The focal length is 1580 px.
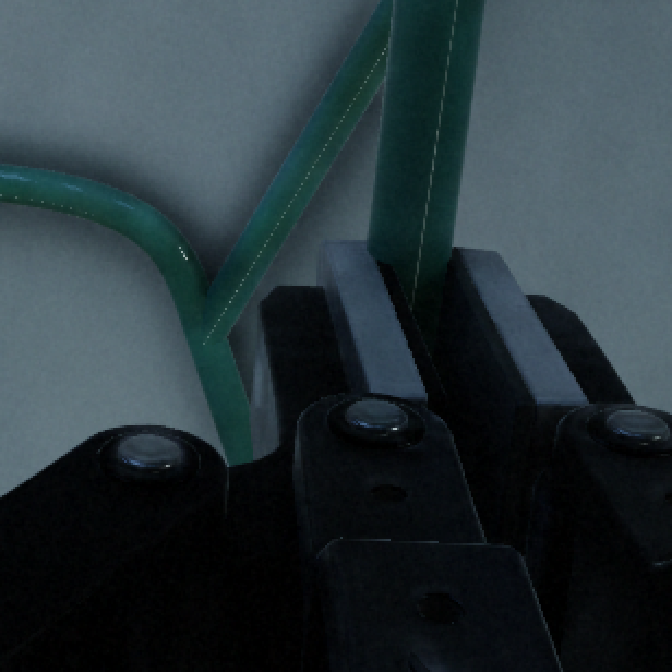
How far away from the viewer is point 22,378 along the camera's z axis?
34.1cm

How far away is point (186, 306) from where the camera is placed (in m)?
0.315

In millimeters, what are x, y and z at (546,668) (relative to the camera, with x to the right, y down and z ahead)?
(12, 18, 93)

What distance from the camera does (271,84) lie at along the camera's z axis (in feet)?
0.982

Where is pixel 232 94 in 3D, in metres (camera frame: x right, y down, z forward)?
(-0.020, -0.046, 0.302)

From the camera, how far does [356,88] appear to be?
0.287 metres

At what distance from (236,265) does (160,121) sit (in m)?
0.032

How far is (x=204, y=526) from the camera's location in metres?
0.115

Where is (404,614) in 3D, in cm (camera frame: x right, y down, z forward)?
(0.4, 1.6, 9.6)

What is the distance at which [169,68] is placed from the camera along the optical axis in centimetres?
30.2

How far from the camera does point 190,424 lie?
33.8 cm

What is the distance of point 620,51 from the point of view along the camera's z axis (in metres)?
0.284

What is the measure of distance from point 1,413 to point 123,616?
0.246 m

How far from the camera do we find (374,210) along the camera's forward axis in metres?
0.159
